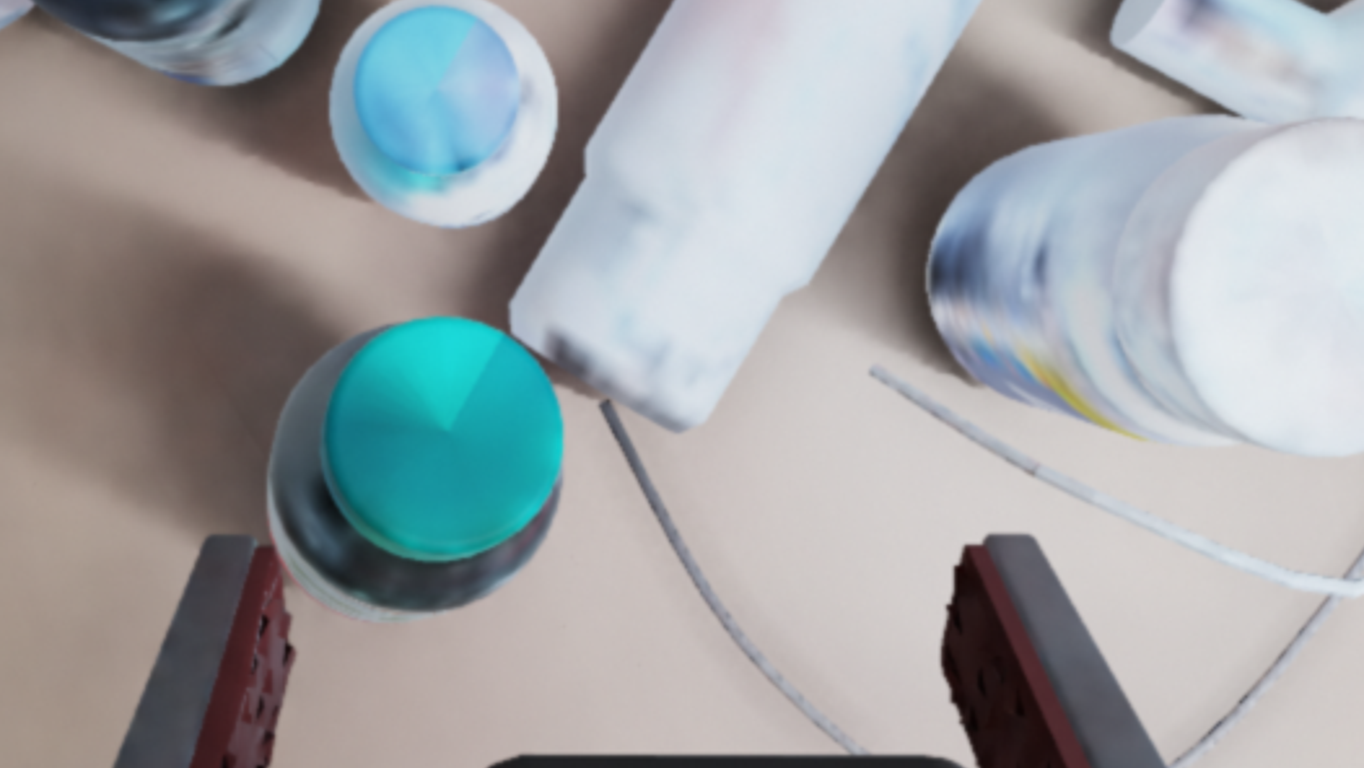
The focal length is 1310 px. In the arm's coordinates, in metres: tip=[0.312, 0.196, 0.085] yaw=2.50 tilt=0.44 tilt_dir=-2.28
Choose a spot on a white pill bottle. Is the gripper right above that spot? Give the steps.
White pill bottle: pixel (989, 284)
Going straight down, the gripper lands at: (552, 411)
Gap right in the image ~ 0.083 m
Gap up in the image ~ 0.031 m
Image right, in the arm's axes = (cos(yaw), sin(yaw)) = (cos(2.50), sin(2.50)) = (-0.801, 0.598)
Image up, in the arm's axes = (-sin(yaw), cos(yaw)) = (-0.598, -0.801)
Move = gap right * image right + gap up * image up = 0.083 * (-0.801, 0.598) + 0.031 * (-0.598, -0.801) = (-0.085, 0.025) m
Target = tip + move = (0.312, 0.196) + (-0.085, 0.025) = (0.227, 0.221) m
Length of the move = sqrt((-0.085)**2 + 0.025**2) = 0.089 m
Lined up (within 0.02 m)? 0.089 >= 0.02, so no
